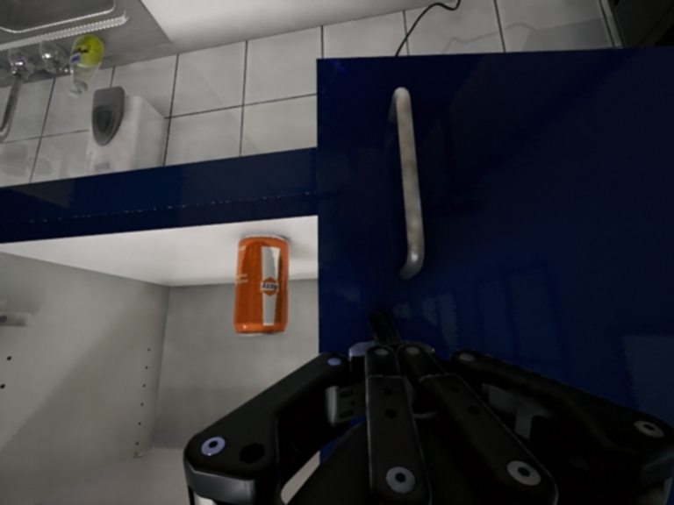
Roughly how far is the grey dispenser panel at (110,118) from the tap spout at (14,86) in the actual scene?
a) 8.0 in
b) 15.4 in
b
Tell me how wide the grey dispenser panel is.
a) 2.9 in
b) 27.7 in
c) 13.1 in
d) 6.1 in
a
Next: overall length of the orange can.
a) 6.2 in
b) 2.7 in
c) 1.8 in
d) 4.1 in
d
5 in wide hole, the orange can pass or not
a) No
b) Yes
b
Who is nearer to the camera, the grey dispenser panel or the orange can?
a) the grey dispenser panel
b) the orange can
b
